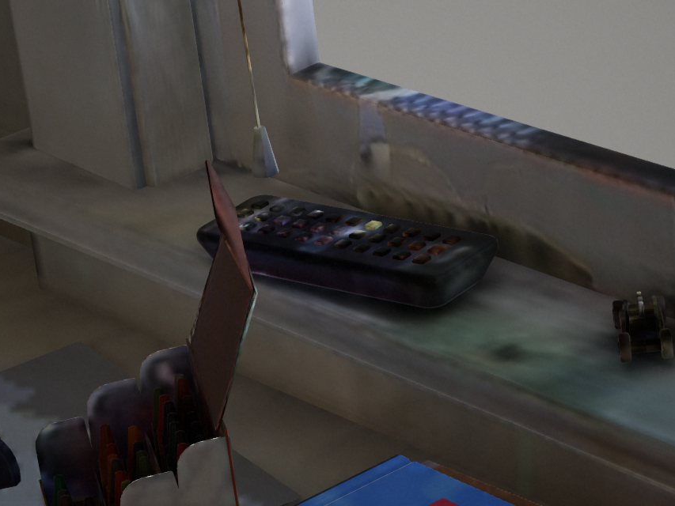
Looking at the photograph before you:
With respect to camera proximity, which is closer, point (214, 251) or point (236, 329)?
point (236, 329)

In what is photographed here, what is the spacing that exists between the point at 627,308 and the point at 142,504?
0.33 meters

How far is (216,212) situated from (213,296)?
0.06m

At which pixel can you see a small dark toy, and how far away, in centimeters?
(642,329), 117.7 centimeters

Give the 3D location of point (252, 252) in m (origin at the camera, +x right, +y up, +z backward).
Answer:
(-0.037, 0.000, -1.291)

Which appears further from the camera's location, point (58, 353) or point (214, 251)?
point (58, 353)

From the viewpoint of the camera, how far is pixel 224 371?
2.980ft

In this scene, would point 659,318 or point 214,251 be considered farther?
point 214,251

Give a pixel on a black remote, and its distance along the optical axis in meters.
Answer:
(292, 243), 1.284 meters

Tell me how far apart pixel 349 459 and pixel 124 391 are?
334mm

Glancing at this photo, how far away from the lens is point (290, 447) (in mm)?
1311

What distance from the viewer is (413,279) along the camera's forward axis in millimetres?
1238

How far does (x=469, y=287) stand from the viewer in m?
1.26

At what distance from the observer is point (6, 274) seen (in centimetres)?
154.0

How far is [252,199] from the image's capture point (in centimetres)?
133.7

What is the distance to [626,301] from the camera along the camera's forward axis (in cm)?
118.4

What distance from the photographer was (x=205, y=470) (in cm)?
90.6

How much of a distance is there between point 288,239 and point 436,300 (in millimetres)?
83

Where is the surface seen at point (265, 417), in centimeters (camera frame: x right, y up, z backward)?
(-3.3, -7.5, -134.2)
